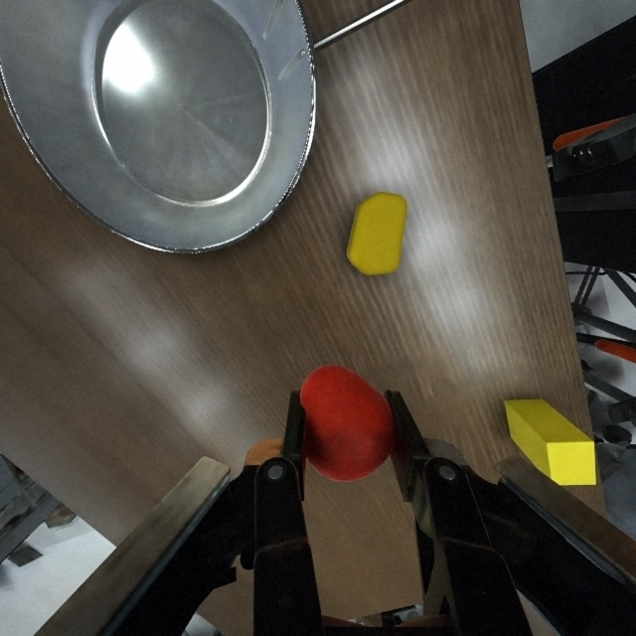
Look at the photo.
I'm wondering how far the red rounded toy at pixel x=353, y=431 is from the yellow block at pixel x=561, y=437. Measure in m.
0.157m.

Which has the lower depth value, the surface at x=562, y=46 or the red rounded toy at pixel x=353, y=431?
The red rounded toy at pixel x=353, y=431.

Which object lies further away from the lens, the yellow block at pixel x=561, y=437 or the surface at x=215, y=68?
The yellow block at pixel x=561, y=437.

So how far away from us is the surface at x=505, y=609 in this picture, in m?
0.046m.

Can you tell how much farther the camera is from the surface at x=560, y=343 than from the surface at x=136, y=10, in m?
0.058m.

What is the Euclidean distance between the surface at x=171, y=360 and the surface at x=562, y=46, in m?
1.121m.

